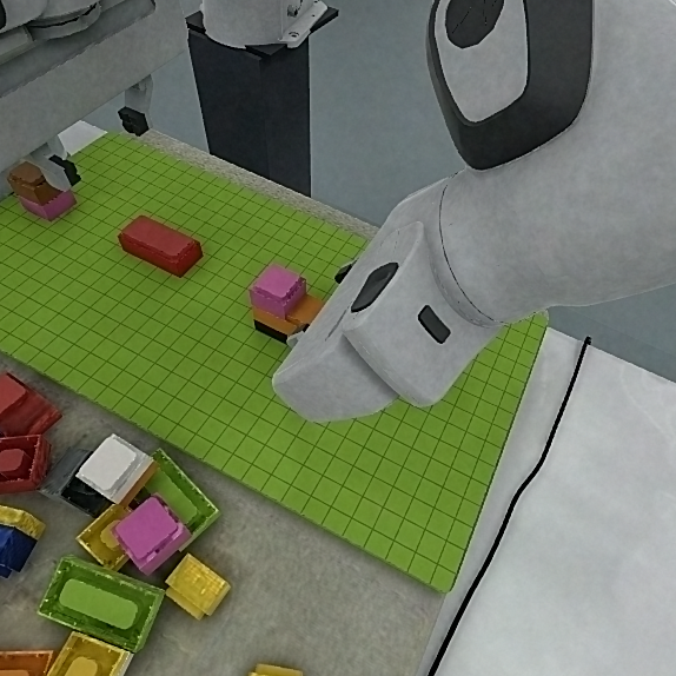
Q1. How far away does pixel 388,433 sit from the point where this was shot?
A1. 394 mm or so.

Q2. Which is closer to where the photo was taken from, pixel 565,140 or pixel 220,622?
A2. Pixel 565,140 is the nearer one.

Q3. If I'm looking through this camera, how far away is pixel 574,504?
A3. Approximately 419 mm.

Q4. How far do you reckon the yellow toy brick at pixel 205,587 is from pixel 565,140?
A4. About 315 mm apart.

Q5. Which of these two is further from the camera: pixel 315,192, the yellow toy brick at pixel 205,587?
A5. It would be pixel 315,192.

